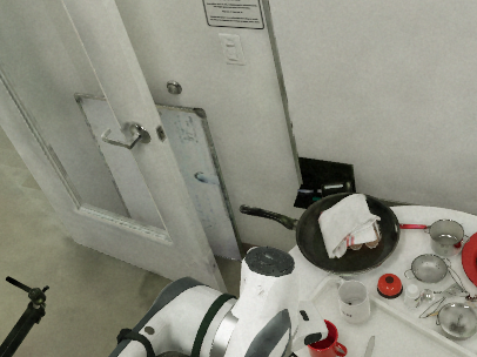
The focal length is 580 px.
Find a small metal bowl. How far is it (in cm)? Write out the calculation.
Position in the image: (428, 270)
Edge pixels: (411, 263), (446, 274)
Apparent size = √((446 − 411)² + (274 − 263)²) = 37 px
Physical size ≈ 9.7 cm
Distance from the camera = focal length × physical size / apparent size = 580 × 9.7 / 37 = 152.1 cm
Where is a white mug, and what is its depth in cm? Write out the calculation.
Position in the image: (357, 291)
Edge pixels: (351, 279), (356, 325)
Apparent size = √((356 − 351)² + (325 − 279)²) = 46 px
Physical size ≈ 12.3 cm
Distance from the camera = focal length × physical size / apparent size = 580 × 12.3 / 46 = 155.1 cm
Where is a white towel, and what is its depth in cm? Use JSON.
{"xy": [337, 224], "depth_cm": 177.0}
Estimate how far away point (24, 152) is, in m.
2.557
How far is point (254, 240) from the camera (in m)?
2.635
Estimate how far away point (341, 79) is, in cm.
177.9
